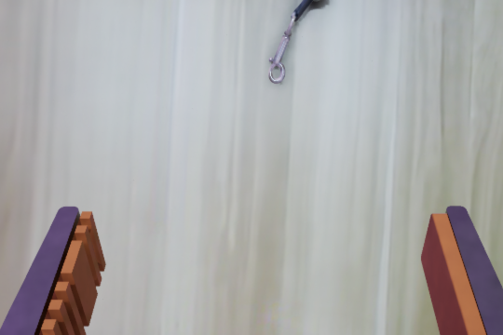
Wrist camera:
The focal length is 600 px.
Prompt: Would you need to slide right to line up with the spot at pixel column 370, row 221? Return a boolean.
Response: True

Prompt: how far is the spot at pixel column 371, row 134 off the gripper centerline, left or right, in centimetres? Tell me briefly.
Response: Estimate: 8.1 centimetres right.

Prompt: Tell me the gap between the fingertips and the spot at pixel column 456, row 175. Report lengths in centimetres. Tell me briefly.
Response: Around 37.8 centimetres, I'd say.

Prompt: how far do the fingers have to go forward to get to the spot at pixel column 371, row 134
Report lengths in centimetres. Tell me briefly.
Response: About 29.2 centimetres.

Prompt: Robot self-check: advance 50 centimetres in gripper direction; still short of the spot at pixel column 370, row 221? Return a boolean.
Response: False

